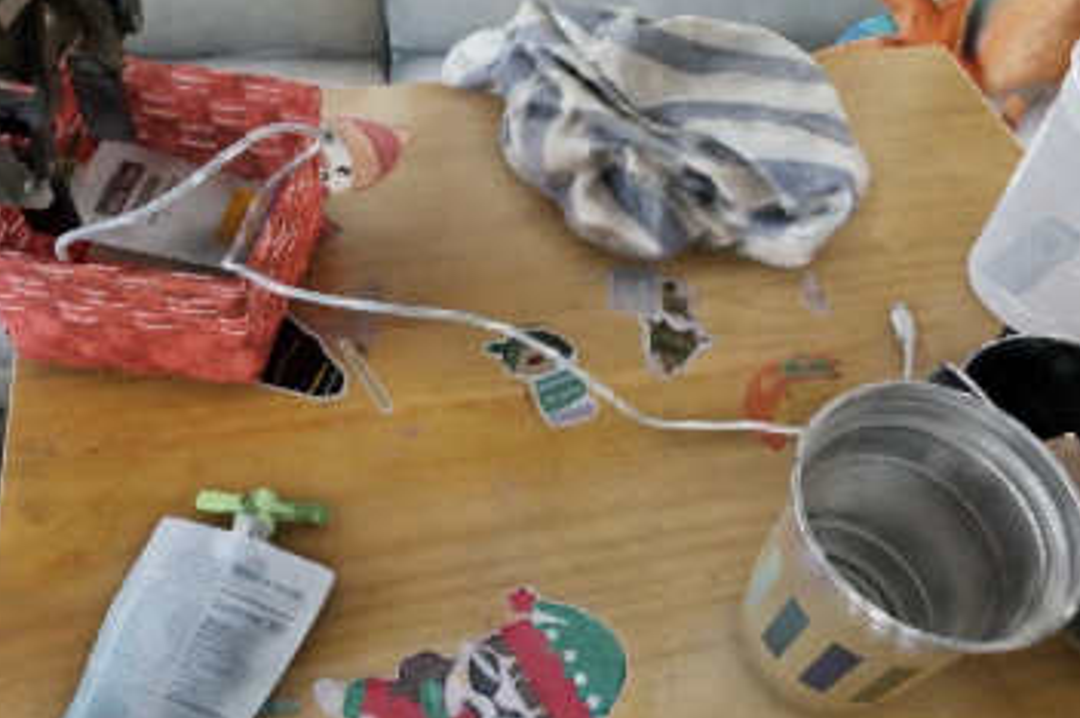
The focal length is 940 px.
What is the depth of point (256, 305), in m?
0.416
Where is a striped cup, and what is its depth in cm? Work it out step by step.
Position in the image: (1004, 550)
Edges: (748, 590), (1067, 469)
Size in the image = sqrt((1067 - 748)^2 + (590 - 469)^2) = 341 px
Physical size ≈ 11.8 cm
Distance = focal length * physical size / size in the image = 940 * 11.8 / 341 = 32.5 cm
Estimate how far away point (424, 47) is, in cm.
145.2
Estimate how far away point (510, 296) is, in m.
0.504
